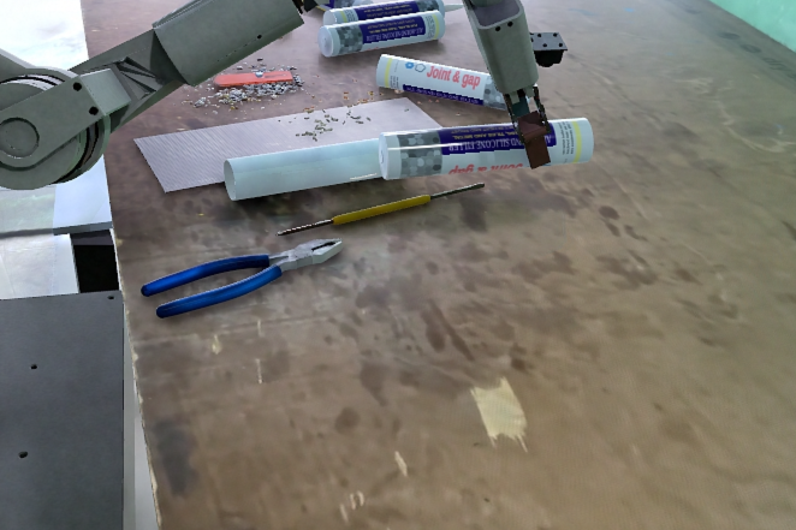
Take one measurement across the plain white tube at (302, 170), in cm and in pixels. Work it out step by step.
Physical size ≈ 4.6 cm
Edge pixels: (299, 149), (305, 188)
Size in pixels = √((305 - 299)² + (188 - 149)²) = 39 px
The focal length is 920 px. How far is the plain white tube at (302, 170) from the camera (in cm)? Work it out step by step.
Depth = focal length × physical size / size in pixels = 920 × 4.6 / 39 = 108.5 cm
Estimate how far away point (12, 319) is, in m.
1.50
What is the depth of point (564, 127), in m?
0.95
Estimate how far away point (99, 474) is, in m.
1.24
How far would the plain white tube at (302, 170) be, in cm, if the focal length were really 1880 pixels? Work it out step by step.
Depth = focal length × physical size / size in pixels = 1880 × 4.6 / 39 = 221.7 cm
